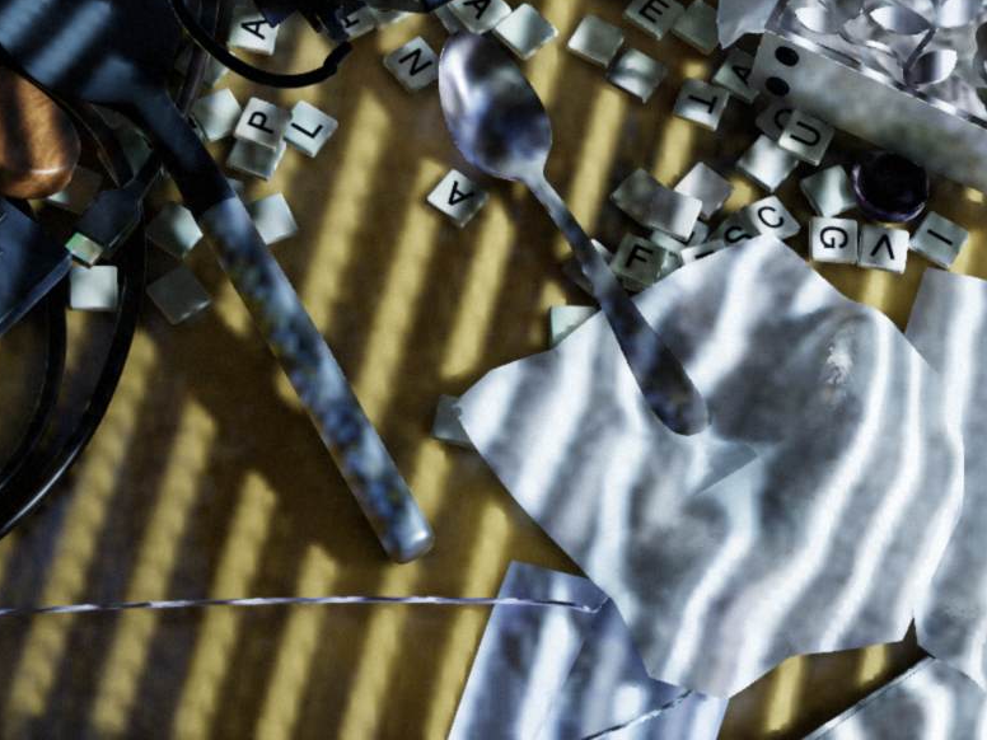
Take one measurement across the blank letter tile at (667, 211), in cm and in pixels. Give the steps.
Physical size ≈ 1.9 cm
Edges: (650, 205), (695, 222)
Size in pixels = sqrt((695 - 650)^2 + (222 - 205)^2) = 48 px
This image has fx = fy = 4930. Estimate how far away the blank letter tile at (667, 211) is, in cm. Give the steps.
Depth = focal length * physical size / size in pixels = 4930 * 1.9 / 48 = 195.1 cm
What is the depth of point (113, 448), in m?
1.868
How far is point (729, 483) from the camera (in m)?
1.870
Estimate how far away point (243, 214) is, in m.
1.887
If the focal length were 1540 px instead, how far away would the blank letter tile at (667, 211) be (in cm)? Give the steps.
Depth = focal length * physical size / size in pixels = 1540 * 1.9 / 48 = 61.0 cm
